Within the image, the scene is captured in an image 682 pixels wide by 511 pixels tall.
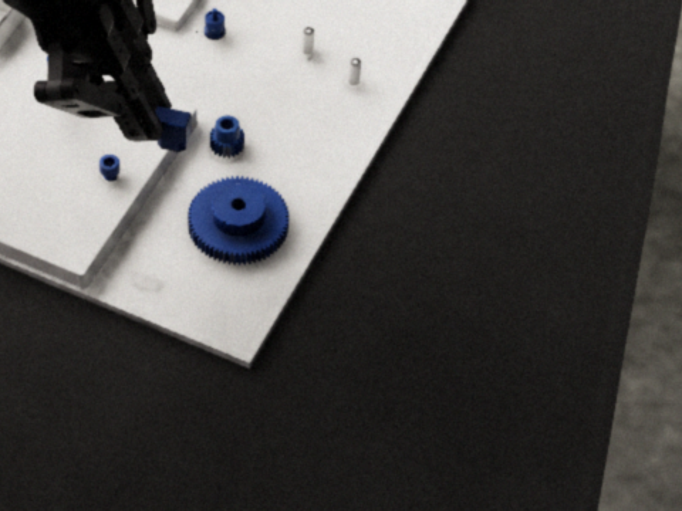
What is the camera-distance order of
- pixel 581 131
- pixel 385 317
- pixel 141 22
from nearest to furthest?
pixel 141 22 < pixel 385 317 < pixel 581 131

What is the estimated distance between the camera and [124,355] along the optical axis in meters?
1.187

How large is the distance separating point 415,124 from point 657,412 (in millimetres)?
881

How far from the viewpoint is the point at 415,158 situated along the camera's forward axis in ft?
4.233

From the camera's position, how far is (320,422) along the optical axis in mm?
1166

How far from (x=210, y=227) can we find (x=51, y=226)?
0.316ft

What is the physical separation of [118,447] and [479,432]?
209 mm

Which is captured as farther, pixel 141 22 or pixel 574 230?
pixel 574 230

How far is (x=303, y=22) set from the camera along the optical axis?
1349 millimetres

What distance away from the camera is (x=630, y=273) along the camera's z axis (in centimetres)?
124.4

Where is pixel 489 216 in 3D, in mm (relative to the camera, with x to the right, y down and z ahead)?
(93, -25, 1265)

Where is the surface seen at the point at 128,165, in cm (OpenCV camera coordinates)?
(-13.2, -5.6, 124.8)

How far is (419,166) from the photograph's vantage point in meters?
1.286

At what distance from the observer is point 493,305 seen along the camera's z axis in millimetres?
1223

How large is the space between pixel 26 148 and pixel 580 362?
36.7 centimetres

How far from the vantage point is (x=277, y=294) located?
1212 millimetres

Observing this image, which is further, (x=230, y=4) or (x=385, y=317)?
(x=230, y=4)
